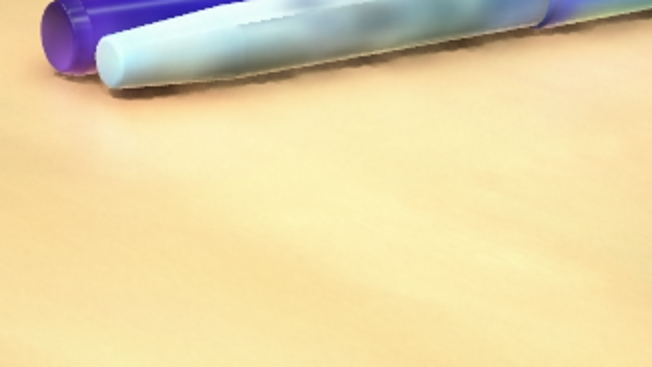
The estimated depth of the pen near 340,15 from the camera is 0.596 m.
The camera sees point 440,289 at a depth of 0.510 m.
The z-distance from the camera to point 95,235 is 0.526 m.
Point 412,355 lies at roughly 0.488 m from the camera.
